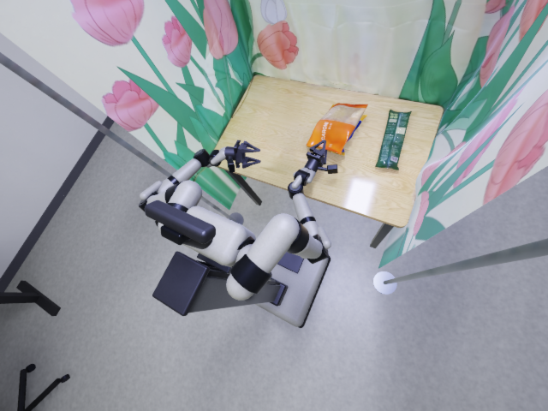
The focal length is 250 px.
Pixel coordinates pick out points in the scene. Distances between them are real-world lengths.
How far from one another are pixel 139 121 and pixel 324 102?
857 mm

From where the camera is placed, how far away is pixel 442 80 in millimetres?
1038

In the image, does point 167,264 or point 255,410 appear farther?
point 167,264

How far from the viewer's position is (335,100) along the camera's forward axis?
1.273m

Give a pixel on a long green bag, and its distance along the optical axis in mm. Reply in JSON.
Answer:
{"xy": [393, 139], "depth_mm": 1114}

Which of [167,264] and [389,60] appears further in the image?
[167,264]

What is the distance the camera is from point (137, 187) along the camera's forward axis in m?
2.357

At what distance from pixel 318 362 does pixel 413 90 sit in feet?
5.236

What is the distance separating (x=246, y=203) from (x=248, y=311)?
2.644 feet

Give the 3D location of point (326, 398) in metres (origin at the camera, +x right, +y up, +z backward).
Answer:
(0.312, -1.146, -1.497)

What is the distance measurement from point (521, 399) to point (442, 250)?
803mm

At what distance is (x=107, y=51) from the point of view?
0.745 metres

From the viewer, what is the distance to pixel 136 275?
206.3cm

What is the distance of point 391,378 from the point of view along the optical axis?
145.5 cm

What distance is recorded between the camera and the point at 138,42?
0.811 meters

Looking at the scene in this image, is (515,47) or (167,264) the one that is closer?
(515,47)

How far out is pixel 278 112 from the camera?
1.332m

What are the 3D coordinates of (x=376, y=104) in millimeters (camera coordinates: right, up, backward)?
(491, 487, -1212)
